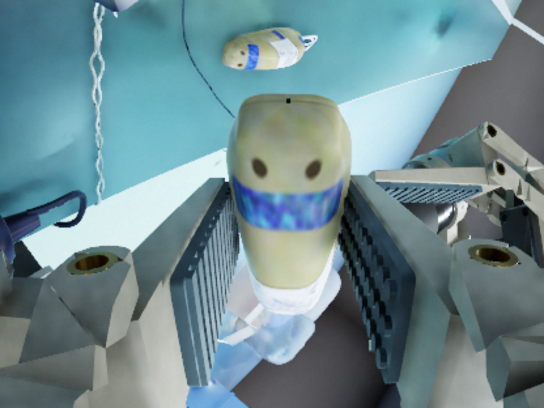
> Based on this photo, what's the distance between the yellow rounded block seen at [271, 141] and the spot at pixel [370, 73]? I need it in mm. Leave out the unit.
595
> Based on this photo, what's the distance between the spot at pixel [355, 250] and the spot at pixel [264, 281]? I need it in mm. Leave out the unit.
26
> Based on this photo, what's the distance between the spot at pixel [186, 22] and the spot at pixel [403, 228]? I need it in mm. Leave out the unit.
240
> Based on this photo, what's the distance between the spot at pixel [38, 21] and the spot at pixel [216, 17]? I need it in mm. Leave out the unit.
138
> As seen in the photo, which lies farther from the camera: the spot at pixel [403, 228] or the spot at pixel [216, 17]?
spot at pixel [216, 17]
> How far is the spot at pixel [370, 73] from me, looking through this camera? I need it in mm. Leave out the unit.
613
